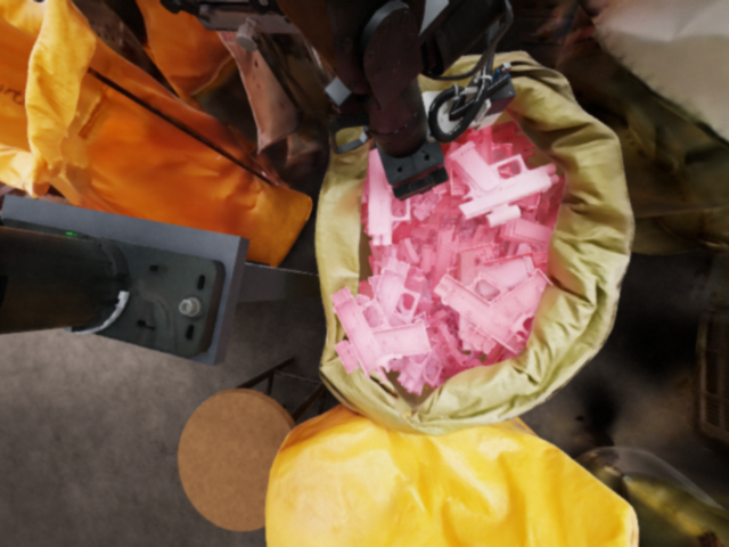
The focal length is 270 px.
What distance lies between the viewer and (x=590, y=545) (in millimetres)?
257

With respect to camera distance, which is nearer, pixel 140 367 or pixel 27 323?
pixel 27 323

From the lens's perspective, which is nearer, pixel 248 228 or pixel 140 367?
pixel 248 228

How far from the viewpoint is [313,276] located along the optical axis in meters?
0.599

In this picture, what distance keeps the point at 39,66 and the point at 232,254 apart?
513 mm

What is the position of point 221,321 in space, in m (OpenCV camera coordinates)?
(-0.102, 0.035, 0.197)

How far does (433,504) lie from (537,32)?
1477 mm

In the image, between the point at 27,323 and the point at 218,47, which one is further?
the point at 218,47

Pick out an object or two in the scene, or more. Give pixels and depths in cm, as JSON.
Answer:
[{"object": "pink toy gun", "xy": [382, 222], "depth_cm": 40.8}, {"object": "round stool", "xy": [248, 447], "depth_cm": 61.6}]

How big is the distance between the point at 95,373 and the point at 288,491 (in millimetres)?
1416

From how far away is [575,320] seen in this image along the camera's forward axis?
1.021ft

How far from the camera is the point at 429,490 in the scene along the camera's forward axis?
0.363m

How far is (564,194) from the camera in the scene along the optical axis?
0.351 m

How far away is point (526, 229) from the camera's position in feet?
1.379

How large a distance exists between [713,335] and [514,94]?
44.57 inches

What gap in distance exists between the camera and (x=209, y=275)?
19.0 centimetres

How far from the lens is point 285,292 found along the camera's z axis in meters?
0.479

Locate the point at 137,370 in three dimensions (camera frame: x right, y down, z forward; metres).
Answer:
(-0.983, 0.422, 1.205)
